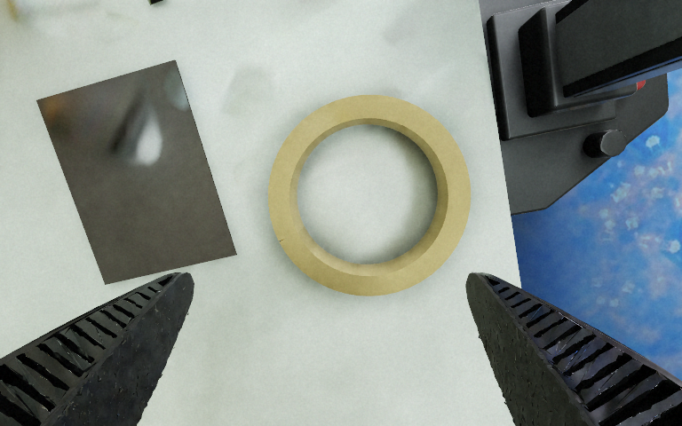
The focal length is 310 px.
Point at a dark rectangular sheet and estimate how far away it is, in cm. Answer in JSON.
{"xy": [178, 214], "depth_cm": 17.1}
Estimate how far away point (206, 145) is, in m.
0.167
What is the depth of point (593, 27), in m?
0.447
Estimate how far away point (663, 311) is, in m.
0.969
